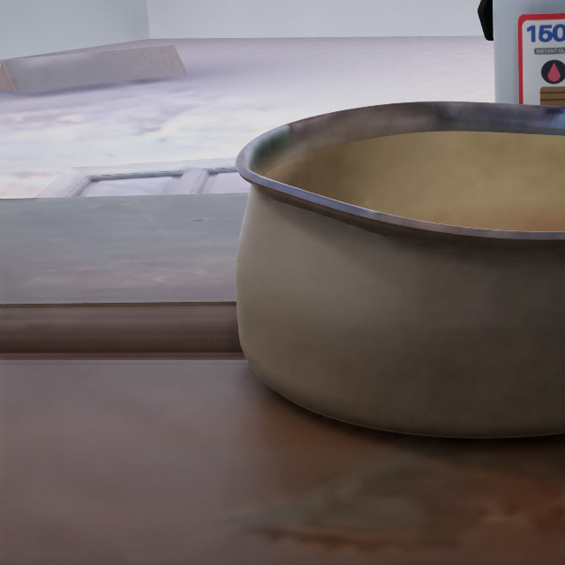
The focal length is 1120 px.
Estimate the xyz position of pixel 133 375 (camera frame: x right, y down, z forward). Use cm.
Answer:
(-4.6, 2.9, 34.5)

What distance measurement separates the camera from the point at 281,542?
24.3 centimetres

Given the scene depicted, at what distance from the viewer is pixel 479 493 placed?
0.259m

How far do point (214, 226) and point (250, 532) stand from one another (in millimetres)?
269

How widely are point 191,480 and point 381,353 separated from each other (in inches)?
2.22

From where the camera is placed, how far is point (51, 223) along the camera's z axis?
52.9 cm

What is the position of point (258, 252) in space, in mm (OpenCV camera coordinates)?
(-7, -8, 315)

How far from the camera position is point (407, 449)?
0.283 meters

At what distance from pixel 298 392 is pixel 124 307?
118 mm

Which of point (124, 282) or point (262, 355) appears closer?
point (262, 355)

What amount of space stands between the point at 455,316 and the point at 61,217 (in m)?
0.311

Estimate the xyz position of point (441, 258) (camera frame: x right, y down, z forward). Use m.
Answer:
(0.038, -0.006, 0.270)

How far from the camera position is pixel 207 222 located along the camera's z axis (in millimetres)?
513

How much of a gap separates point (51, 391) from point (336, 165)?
0.417ft

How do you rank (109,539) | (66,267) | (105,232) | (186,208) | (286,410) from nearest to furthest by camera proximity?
(109,539), (286,410), (66,267), (105,232), (186,208)

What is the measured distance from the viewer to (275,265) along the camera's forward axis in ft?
1.002

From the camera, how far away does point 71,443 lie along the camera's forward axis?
0.983 feet

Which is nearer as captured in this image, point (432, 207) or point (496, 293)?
point (496, 293)

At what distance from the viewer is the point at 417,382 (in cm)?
27.7

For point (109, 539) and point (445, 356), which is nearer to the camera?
point (109, 539)

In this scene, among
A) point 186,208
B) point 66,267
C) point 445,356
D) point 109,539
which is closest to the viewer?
point 109,539

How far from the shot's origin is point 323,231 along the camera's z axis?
293 millimetres

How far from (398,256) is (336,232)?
0.83 inches
